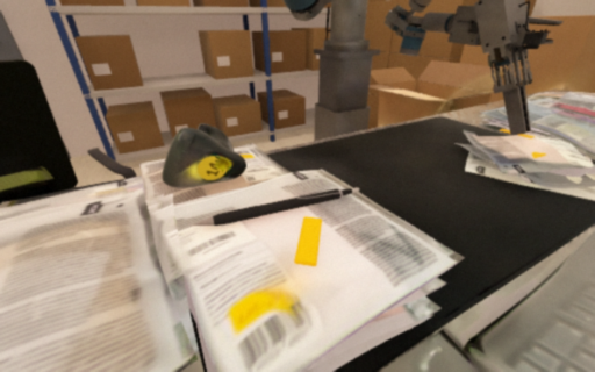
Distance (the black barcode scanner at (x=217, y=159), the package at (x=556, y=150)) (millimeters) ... 533
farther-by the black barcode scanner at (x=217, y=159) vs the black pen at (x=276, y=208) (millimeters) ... 74
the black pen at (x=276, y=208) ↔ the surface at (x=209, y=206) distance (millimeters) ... 63
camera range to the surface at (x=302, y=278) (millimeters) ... 171
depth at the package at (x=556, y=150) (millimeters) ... 448
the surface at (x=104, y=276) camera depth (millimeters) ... 143
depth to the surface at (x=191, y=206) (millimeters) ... 242
